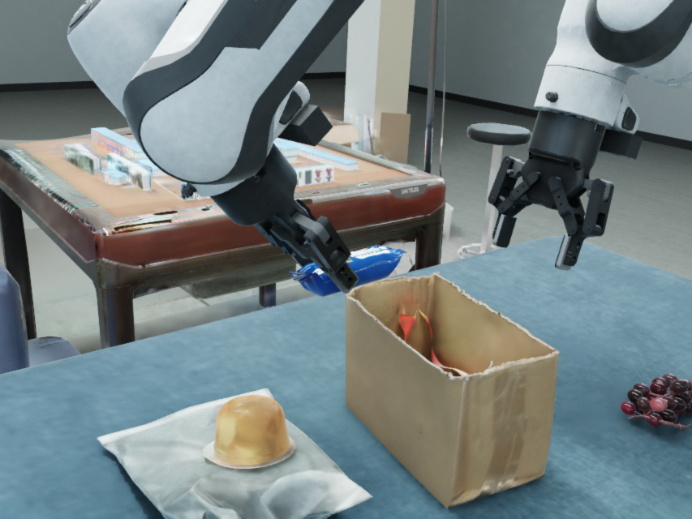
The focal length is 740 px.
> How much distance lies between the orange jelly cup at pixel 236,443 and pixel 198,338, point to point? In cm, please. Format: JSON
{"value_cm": 39.7}
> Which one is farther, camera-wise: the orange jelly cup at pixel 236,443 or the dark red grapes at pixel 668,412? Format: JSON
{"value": "dark red grapes"}
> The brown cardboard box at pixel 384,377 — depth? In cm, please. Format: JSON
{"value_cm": 82.9}
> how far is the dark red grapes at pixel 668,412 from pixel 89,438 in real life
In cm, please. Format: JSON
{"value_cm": 68.9}
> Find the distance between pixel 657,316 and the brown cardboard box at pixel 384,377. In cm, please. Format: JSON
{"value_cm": 63.4}
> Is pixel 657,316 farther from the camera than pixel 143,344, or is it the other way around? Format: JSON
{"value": "pixel 657,316"}
